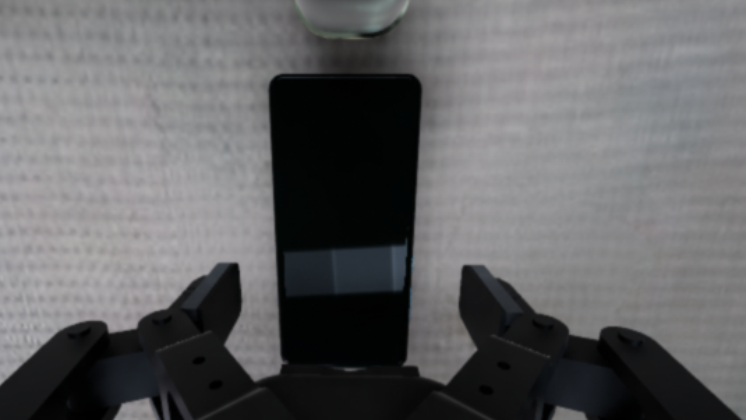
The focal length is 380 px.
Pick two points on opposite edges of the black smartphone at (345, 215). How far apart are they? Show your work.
Real size ≈ 16.1 cm
Edges: (345, 74), (345, 368)
Apparent size = 368 − 74 = 294 px
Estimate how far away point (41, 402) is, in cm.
7.3
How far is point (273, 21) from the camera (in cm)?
20.0
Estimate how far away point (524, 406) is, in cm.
6.8
